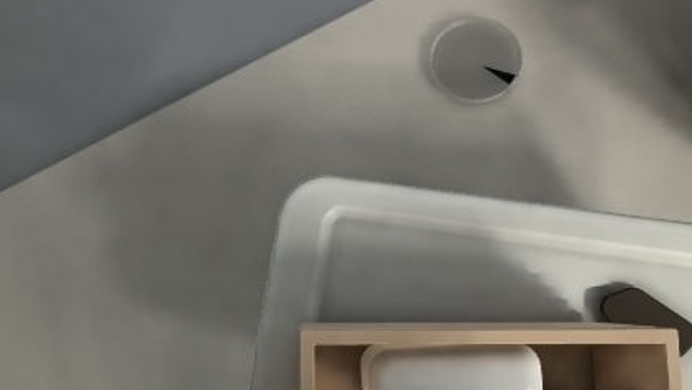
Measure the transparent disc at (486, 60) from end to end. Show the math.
Physical span: about 7.5 cm
Edges: (429, 60), (522, 60)
Apparent span = 522 - 429 = 93 px
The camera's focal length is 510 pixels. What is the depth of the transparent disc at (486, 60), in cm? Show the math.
Depth = focal length * physical span / apparent span = 510 * 7.5 / 93 = 41.1 cm
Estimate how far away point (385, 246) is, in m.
0.293
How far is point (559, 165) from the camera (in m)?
0.405
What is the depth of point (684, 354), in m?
0.271
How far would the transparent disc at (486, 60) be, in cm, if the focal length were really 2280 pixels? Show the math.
Depth = focal length * physical span / apparent span = 2280 * 7.5 / 93 = 183.9 cm
